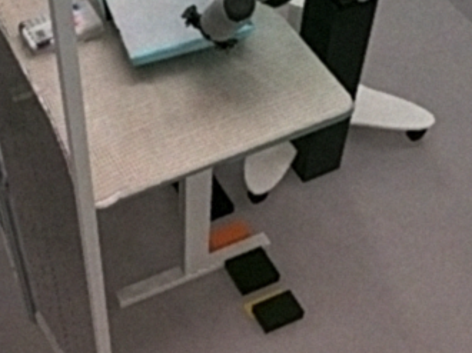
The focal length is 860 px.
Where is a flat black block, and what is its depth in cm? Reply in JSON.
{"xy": [243, 266], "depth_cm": 265.3}
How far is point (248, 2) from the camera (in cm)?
180.2
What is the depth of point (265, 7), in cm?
229.6
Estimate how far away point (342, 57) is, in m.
2.453
